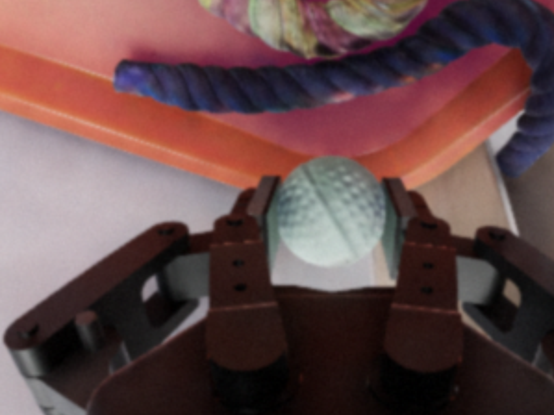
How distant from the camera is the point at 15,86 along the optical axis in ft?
0.46

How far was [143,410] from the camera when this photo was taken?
5.8cm

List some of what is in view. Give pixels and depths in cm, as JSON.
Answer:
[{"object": "green ball", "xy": [317, 228], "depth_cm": 13.3}, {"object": "dark blue rope", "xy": [217, 88], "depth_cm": 14.1}]

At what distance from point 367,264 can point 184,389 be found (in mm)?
158

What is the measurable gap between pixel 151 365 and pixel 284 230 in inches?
3.18

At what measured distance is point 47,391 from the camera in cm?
7.2

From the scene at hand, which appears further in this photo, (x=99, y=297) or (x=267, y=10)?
(x=267, y=10)

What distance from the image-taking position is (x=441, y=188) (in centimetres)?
17.5

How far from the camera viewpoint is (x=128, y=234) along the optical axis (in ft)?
0.51

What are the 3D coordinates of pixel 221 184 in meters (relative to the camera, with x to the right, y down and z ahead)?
(-0.025, -0.010, 0.189)

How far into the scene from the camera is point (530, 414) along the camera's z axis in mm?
51

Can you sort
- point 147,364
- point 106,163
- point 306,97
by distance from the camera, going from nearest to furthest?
point 147,364
point 306,97
point 106,163

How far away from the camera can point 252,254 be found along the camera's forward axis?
8.9 centimetres

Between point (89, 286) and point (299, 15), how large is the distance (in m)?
0.09

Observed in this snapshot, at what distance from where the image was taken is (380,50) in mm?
130

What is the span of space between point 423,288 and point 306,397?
0.03 meters

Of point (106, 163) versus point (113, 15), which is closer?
point (113, 15)

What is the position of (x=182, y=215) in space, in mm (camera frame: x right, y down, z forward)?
(-39, 3, 172)
